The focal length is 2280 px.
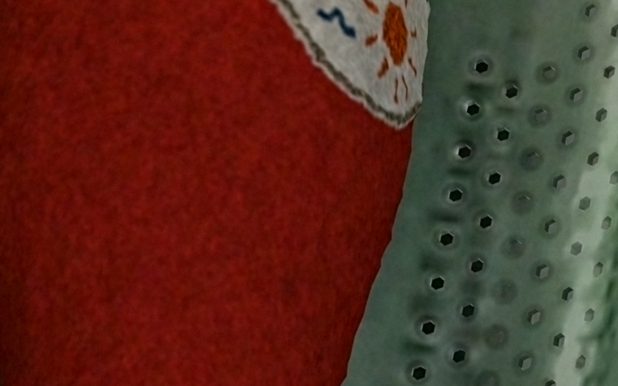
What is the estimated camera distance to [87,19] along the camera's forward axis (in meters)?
0.360

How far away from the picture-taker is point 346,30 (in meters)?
0.364

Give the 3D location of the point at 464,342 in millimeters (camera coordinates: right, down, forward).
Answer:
(30, 29, 436)

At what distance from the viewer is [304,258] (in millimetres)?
349

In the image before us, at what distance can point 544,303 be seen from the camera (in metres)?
0.432

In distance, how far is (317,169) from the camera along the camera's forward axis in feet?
1.165

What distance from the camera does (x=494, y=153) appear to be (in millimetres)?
447

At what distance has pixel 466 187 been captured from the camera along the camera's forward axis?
1.465 feet

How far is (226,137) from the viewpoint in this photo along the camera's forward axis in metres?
0.350

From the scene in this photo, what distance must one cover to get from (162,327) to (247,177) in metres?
0.028

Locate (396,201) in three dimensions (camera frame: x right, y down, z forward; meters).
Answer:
(0.015, 0.001, 0.379)

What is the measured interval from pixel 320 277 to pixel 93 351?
0.126ft

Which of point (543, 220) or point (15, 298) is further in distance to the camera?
point (543, 220)

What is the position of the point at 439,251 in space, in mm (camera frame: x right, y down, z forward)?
(25, 11, 443)

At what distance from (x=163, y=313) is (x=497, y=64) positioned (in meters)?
0.137

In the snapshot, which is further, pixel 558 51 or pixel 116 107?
pixel 558 51

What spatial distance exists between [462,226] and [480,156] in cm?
1.5

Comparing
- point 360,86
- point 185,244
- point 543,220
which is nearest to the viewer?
point 185,244

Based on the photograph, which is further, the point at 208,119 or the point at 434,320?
the point at 434,320

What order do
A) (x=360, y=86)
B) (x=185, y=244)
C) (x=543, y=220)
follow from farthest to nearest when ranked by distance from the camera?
(x=543, y=220)
(x=360, y=86)
(x=185, y=244)

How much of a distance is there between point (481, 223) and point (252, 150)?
0.370 feet

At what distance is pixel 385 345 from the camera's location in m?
0.439
